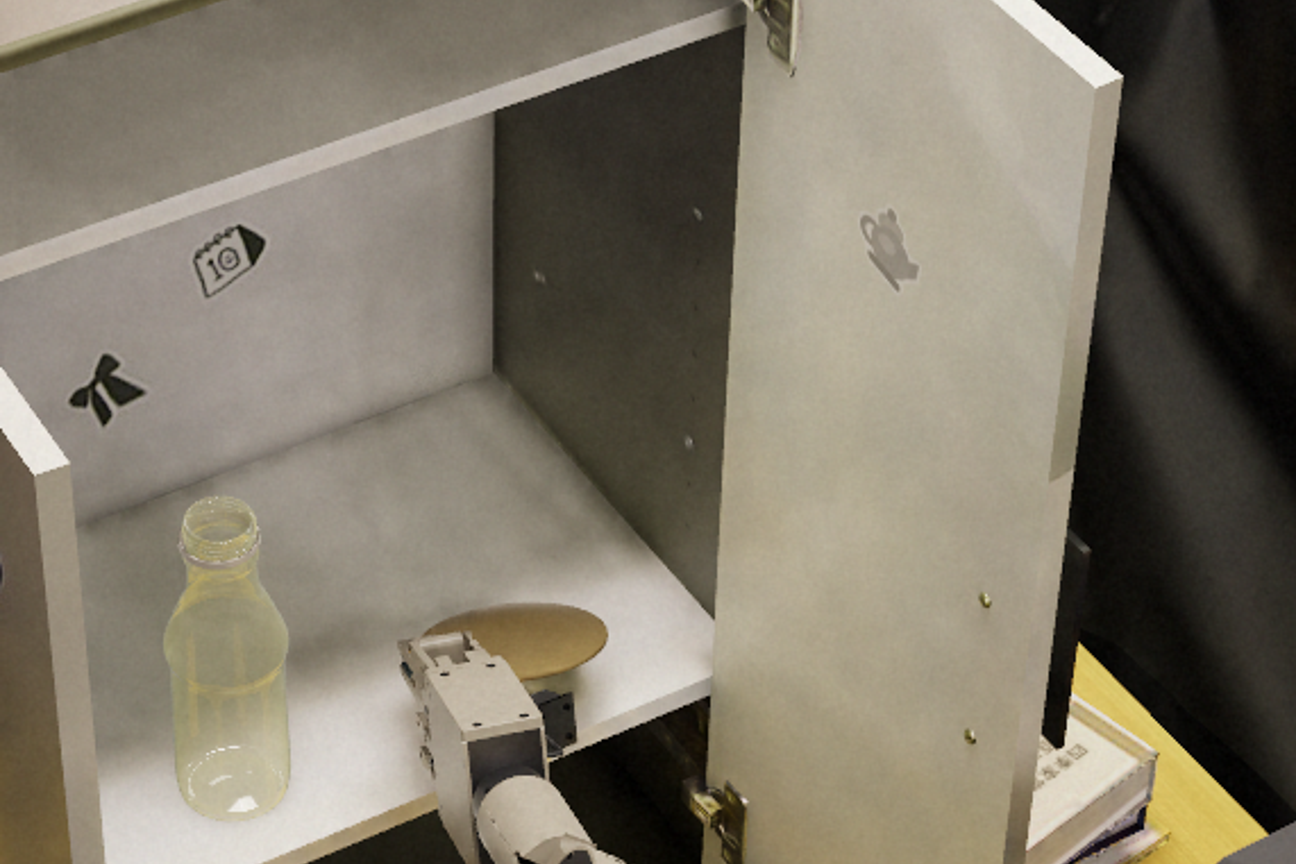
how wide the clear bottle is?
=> about 0.06m
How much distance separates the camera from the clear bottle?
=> about 2.26m
